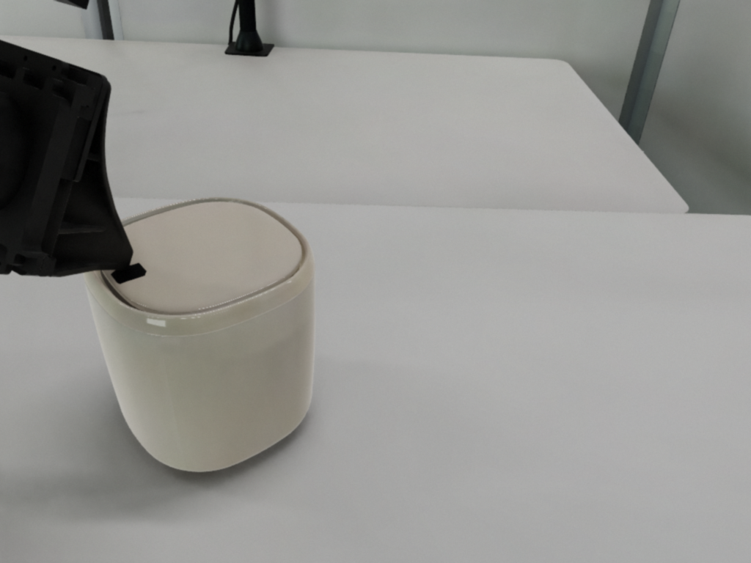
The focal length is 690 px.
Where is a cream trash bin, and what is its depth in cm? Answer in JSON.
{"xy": [207, 393], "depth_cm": 40.4}
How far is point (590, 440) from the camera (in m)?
0.50
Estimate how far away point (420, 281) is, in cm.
65.8
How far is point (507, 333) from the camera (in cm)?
59.9
